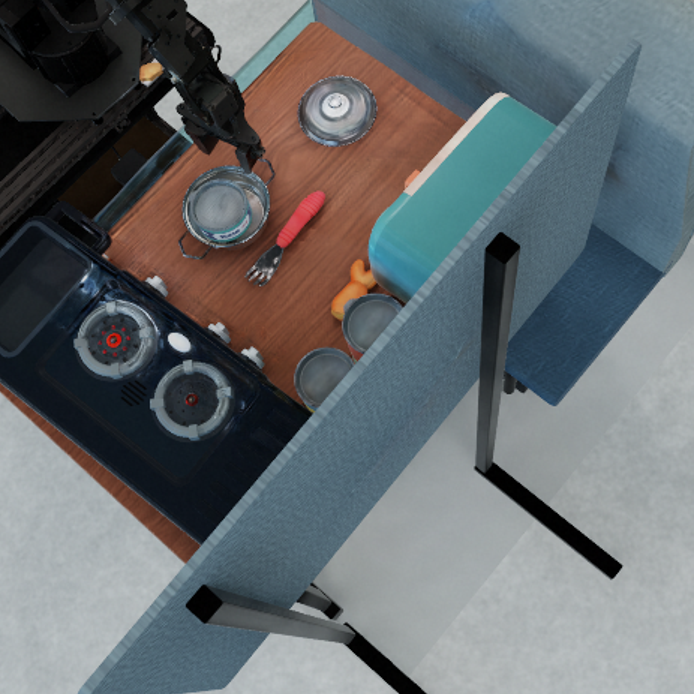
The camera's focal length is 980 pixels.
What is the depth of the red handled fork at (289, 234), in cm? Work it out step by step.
Real span: about 11.8 cm
Edge pixels: (260, 272), (323, 192)
Span in the image = sqrt((323 - 260)^2 + (272 - 192)^2) = 102 px
Distance = focal length * real span / span in the image = 980 * 11.8 / 102 = 113.4 cm
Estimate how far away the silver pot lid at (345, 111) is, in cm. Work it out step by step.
Real span: about 9.4 cm
Edge pixels: (297, 111), (375, 111)
Span in the image = 375 - 297 = 78 px
Distance = focal length * real span / span in the image = 980 * 9.4 / 78 = 118.1 cm
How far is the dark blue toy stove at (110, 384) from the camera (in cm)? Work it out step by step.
Real span: about 17.9 cm
Edge pixels: (66, 436), (176, 307)
Span in the image = sqrt((176 - 66)^2 + (436 - 307)^2) = 170 px
Distance = focal length * real span / span in the image = 980 * 17.9 / 170 = 103.2 cm
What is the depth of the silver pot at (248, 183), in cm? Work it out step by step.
Real span: about 10.0 cm
Edge pixels: (183, 217), (269, 201)
Span in the image = sqrt((269 - 183)^2 + (217 - 201)^2) = 87 px
Distance = focal length * real span / span in the image = 980 * 10.0 / 87 = 112.6 cm
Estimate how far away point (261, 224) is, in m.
1.102
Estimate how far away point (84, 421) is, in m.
1.035
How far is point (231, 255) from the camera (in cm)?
112.4
